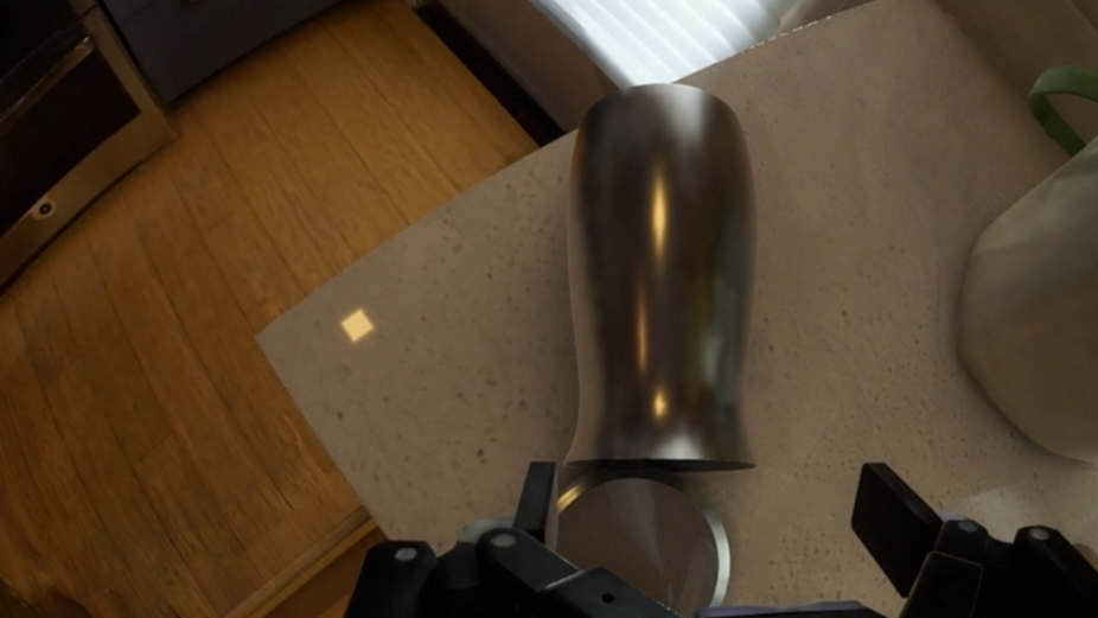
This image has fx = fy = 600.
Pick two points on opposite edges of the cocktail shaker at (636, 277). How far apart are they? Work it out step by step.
True size: about 7.5 cm
Endpoints: (569, 277), (755, 277)
Size in the image = 755 - 569 = 186 px
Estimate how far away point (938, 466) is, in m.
0.314
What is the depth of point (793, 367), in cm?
30.6
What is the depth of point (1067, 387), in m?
0.264
